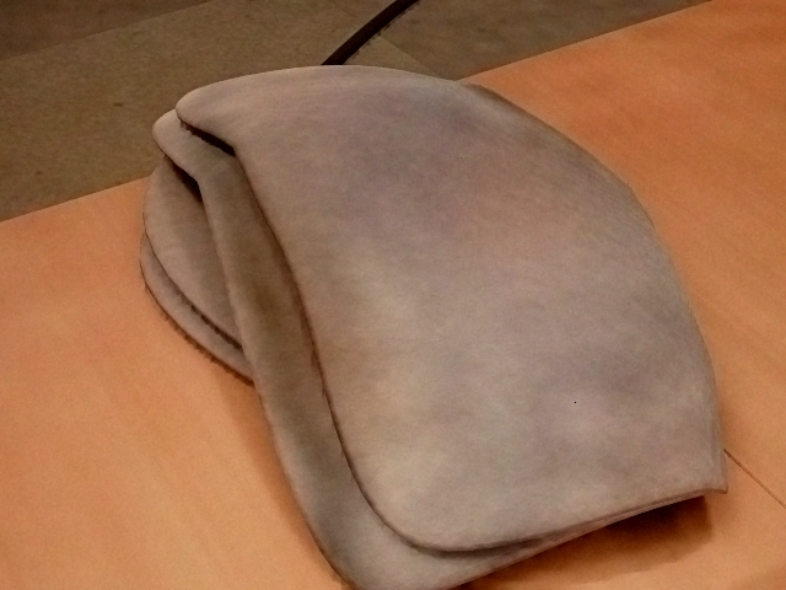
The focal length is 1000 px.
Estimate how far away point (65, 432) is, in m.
0.157
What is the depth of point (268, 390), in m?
0.150
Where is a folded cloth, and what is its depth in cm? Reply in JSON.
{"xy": [437, 325], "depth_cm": 15.0}
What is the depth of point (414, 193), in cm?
16.2
